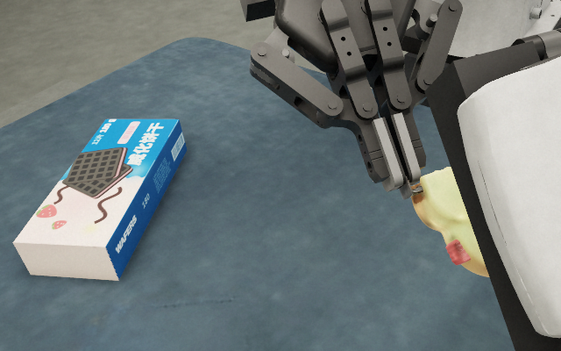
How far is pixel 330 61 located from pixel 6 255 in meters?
0.444

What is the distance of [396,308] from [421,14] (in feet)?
0.848

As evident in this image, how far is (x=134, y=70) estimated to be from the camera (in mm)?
916

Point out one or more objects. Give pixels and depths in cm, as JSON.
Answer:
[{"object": "cookie box", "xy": [95, 191], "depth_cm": 60.6}]

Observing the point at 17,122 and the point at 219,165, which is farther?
the point at 17,122

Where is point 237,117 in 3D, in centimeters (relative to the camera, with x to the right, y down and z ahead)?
(-5.6, -7.5, 77.3)

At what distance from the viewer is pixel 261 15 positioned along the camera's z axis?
1.374 ft

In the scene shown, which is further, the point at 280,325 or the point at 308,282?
the point at 308,282

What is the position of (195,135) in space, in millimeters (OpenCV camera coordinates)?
(-106, -50, 750)

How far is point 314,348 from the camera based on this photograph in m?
0.480

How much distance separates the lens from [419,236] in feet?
1.853

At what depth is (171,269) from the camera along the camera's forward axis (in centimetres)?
56.9

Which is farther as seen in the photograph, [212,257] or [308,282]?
[212,257]

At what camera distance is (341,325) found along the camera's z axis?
49.4 centimetres

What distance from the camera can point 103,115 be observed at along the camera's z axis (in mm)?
818

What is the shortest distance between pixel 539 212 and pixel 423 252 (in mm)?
422

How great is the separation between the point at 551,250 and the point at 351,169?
1.716 ft

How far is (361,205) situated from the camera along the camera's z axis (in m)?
0.609
